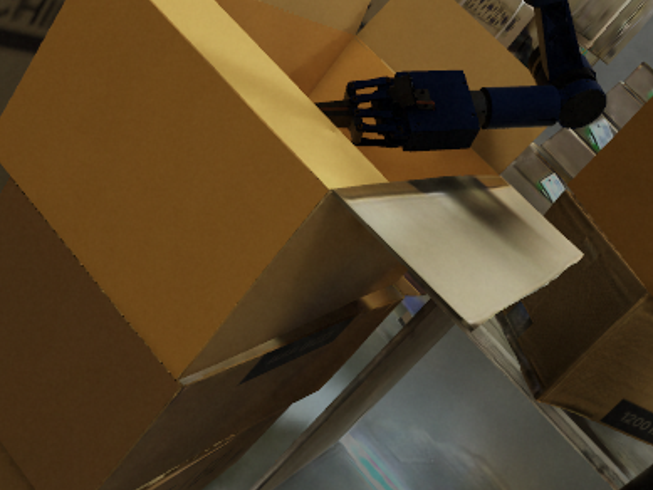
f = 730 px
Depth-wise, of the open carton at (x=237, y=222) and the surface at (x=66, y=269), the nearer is the open carton at (x=237, y=222).
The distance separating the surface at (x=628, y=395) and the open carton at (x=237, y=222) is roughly 0.884 metres.
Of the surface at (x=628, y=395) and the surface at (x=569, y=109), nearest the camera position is the surface at (x=569, y=109).
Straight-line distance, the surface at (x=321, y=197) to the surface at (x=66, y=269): 0.305 metres.
